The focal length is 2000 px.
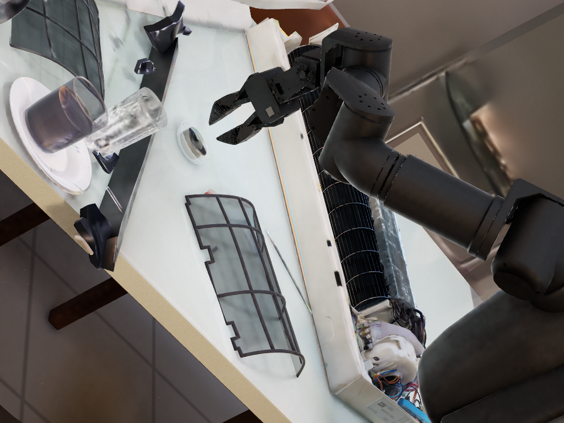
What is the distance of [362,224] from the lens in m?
3.627

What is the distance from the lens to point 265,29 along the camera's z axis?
3.868 m

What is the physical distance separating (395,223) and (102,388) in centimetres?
100.7

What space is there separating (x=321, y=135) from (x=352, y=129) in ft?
0.415

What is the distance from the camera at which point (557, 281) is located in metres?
2.816

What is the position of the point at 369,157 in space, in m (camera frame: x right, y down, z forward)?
(0.124, -0.076, 2.829)

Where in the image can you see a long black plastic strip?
[109,227]

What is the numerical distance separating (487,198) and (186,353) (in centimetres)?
213.0

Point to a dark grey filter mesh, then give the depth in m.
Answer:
(228, 243), 3.224 m

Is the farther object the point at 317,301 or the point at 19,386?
the point at 19,386

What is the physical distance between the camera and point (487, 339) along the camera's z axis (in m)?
2.897

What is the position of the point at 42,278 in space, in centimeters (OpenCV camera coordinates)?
(-52.5, 14.8, 438.0)

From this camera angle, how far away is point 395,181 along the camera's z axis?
2.815 meters

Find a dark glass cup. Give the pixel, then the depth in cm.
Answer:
(79, 117), 281.3 cm

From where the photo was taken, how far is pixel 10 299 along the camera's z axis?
420.9cm

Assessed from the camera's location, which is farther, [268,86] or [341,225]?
[341,225]

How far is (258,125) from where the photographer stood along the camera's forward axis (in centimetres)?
328.0

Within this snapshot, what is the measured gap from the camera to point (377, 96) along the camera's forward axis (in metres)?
2.903

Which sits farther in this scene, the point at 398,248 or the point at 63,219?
the point at 398,248

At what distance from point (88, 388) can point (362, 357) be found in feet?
3.336

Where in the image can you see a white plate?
[77, 162]
